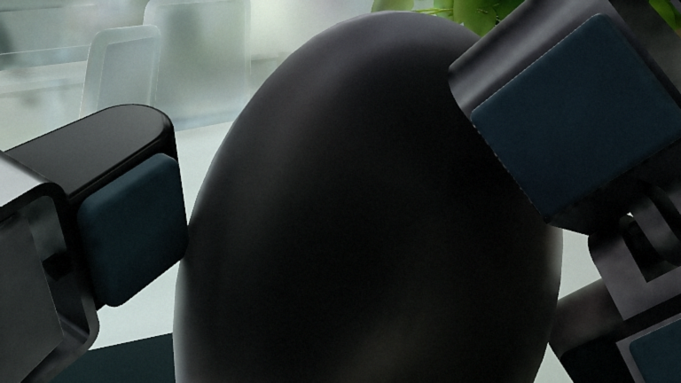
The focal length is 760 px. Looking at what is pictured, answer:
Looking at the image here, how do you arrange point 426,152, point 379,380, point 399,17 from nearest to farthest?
point 379,380 → point 426,152 → point 399,17

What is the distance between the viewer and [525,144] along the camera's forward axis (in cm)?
10.0

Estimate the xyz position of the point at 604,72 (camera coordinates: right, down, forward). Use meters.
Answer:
(0.032, -0.014, 0.092)

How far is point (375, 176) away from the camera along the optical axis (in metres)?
0.121

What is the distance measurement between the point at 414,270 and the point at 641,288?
0.032 metres

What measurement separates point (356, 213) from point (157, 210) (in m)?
0.032

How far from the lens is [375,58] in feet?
0.461

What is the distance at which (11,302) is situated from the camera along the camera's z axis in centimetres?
10.7

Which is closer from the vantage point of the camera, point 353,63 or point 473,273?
point 473,273

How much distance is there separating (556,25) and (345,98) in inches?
1.76

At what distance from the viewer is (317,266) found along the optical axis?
4.41 inches

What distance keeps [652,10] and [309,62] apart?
0.205ft

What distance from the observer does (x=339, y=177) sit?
0.120 meters

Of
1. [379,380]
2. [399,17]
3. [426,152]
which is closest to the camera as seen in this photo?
[379,380]

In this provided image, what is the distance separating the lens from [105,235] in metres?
0.113

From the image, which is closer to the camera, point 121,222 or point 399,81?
point 121,222

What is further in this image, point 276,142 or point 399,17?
point 399,17

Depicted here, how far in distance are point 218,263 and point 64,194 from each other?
2.5 cm

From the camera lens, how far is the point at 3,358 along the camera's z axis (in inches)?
4.28

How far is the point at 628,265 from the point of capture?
10.6 centimetres

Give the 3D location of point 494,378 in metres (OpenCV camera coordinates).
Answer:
(0.023, 0.028, 0.115)

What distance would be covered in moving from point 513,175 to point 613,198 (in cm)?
1.3

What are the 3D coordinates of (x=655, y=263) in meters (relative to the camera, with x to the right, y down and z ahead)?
(0.045, 0.010, 0.108)
